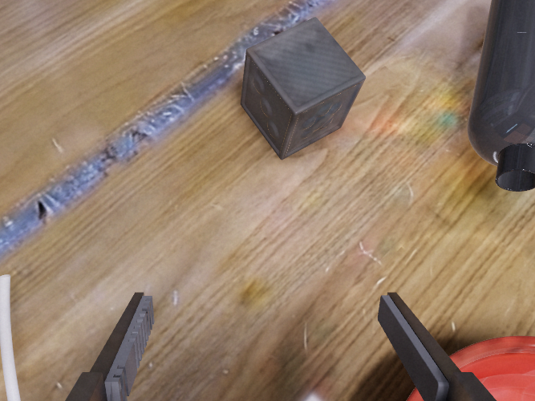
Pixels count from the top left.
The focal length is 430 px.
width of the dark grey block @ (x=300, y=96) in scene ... 7.6cm
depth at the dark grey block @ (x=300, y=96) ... 25.8cm
